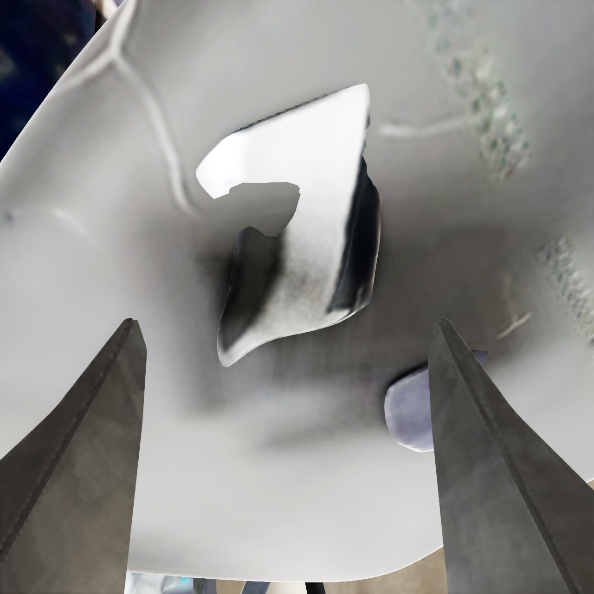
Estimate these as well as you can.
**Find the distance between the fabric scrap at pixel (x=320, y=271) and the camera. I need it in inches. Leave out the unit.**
4.9

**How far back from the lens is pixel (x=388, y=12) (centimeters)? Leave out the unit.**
9.6

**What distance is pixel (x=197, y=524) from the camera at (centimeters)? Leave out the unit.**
24.5

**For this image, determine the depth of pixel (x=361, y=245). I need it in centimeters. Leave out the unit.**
13.1

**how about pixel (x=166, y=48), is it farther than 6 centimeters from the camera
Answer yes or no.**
Yes.

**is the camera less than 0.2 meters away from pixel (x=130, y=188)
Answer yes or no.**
Yes.

